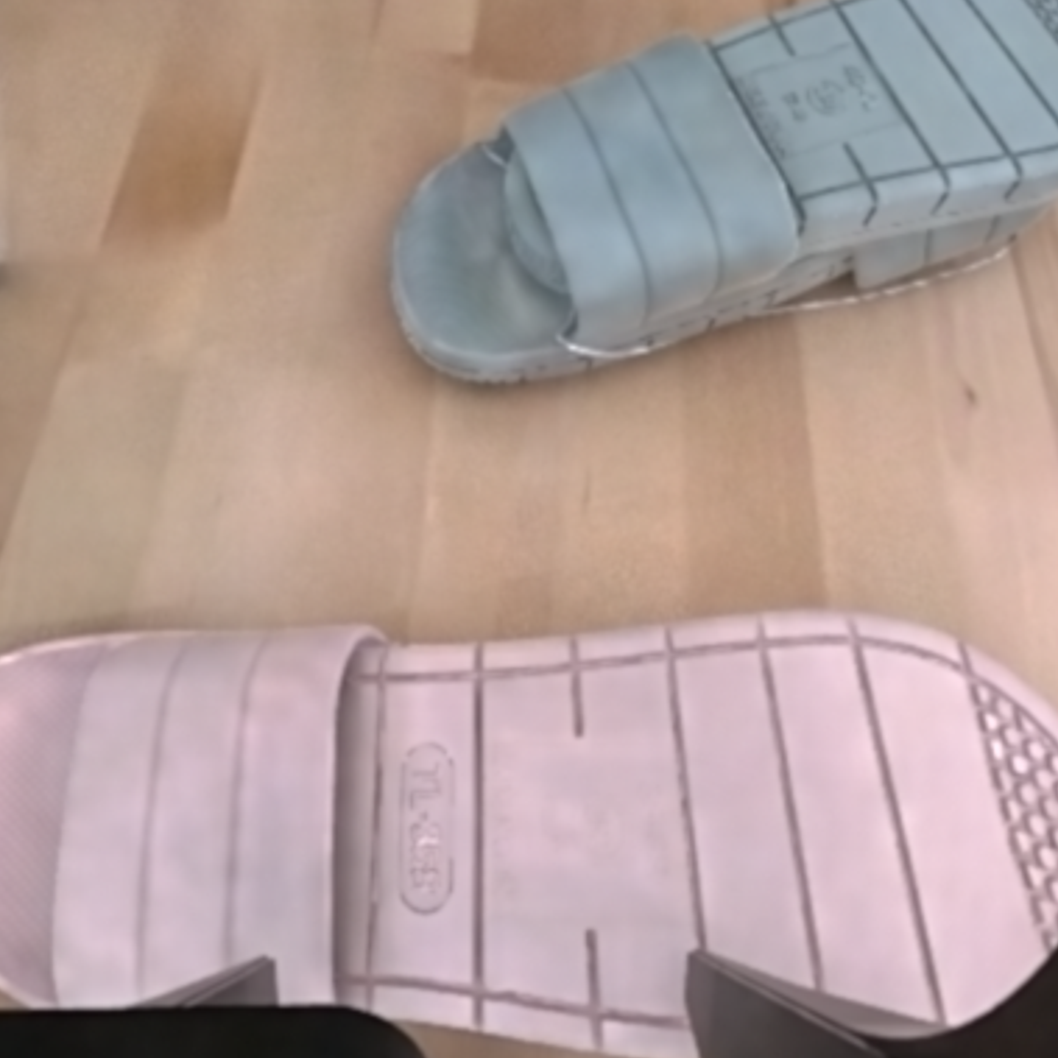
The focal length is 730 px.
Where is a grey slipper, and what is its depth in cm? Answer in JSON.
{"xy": [637, 194], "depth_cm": 24.0}
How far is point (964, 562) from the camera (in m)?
0.258
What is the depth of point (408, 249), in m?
0.272
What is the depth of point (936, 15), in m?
0.273
